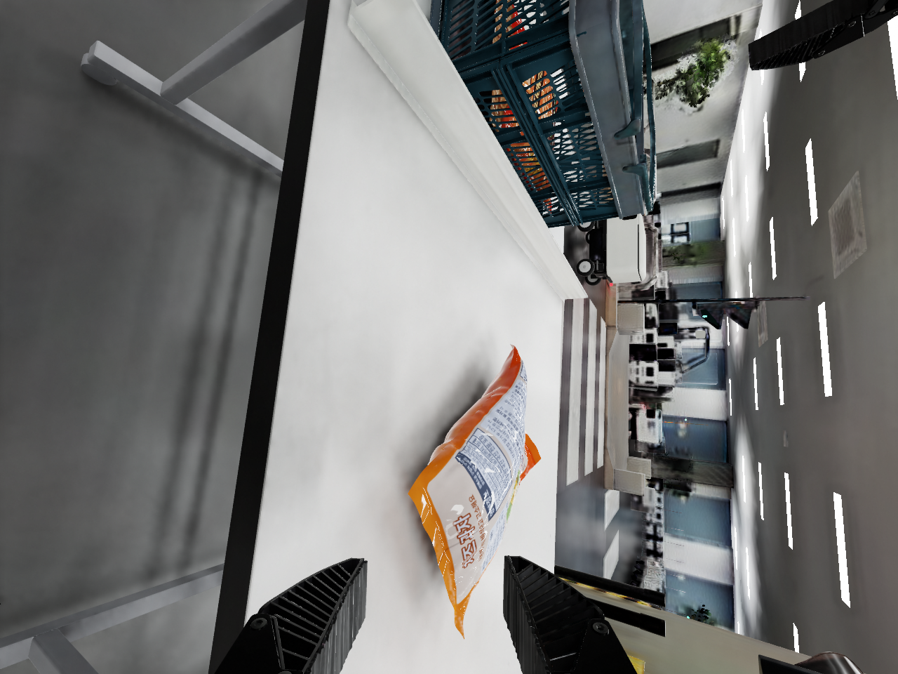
- offset to the dark teal basket seen at (612, 84), gripper frame (centimetres; count right and up and forward as positive): [+14, +32, +11]
- the white divider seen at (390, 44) alignment move from the gripper axis (centimetres; count right and up as positive): [-4, +32]
- sideways and up-down end effector shift to the point at (443, 267) (centimetres; use signs: + is right and up): [+0, +18]
- finger-to-orange snack bag seen at (473, 509) gap (centimetres): 10
- fingertips → the point at (385, 16) (centimetres): 33
- fingertips to the point at (401, 642) (centimetres): 17
- remaining fingertip advance to the white divider (centimetres): 8
